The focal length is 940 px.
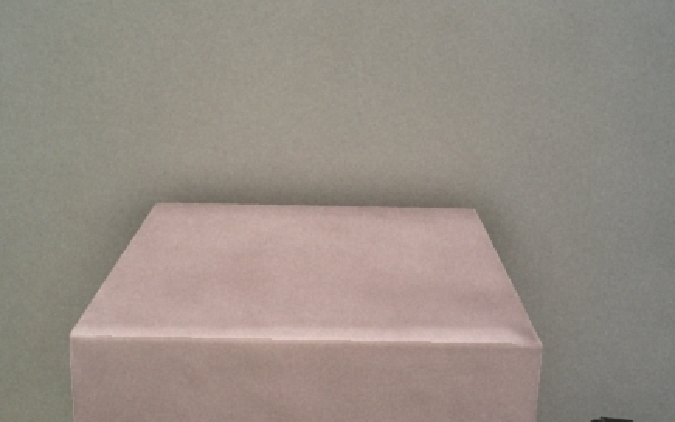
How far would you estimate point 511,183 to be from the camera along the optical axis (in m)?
0.174

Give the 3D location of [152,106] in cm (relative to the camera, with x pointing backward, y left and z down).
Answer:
(-17.0, 3.3, -1.9)

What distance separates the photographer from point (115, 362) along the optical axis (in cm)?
11.9

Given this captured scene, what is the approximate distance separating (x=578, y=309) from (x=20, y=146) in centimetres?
10.9

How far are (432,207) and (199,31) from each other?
0.174 feet

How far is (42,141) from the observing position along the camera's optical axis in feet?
0.565

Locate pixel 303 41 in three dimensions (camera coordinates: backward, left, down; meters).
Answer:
(-0.167, 0.006, -0.030)

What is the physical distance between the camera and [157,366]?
11.9cm

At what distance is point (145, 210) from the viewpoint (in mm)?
176

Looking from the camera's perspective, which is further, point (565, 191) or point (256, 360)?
point (565, 191)

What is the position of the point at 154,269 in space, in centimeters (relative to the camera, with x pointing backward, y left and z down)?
(-14.0, 2.7, 0.9)

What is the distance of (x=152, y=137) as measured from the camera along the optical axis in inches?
6.77

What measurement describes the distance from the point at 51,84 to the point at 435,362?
0.091 metres

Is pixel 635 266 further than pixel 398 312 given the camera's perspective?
Yes

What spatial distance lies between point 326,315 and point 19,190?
78mm

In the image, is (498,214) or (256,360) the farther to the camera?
(498,214)

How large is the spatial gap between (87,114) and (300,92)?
39 millimetres

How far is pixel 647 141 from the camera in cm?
17.2

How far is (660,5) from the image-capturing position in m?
0.165

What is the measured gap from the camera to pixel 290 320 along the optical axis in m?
0.123

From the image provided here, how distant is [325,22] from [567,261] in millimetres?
64
